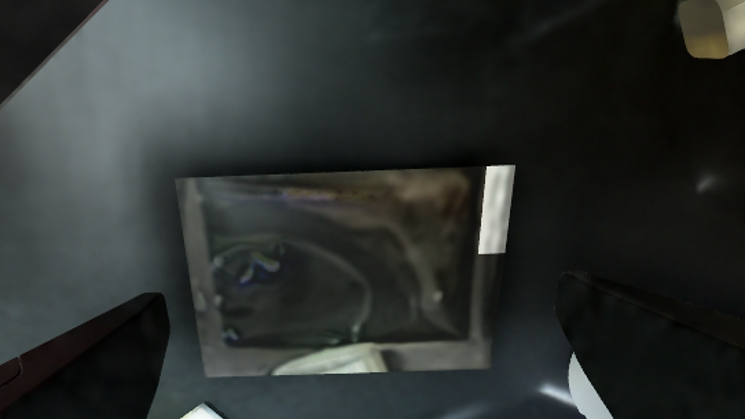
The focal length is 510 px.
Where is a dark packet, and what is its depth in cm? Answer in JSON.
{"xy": [374, 238], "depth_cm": 12.5}
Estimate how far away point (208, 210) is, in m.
0.125
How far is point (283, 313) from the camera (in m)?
0.134
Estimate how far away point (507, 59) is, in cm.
11.6
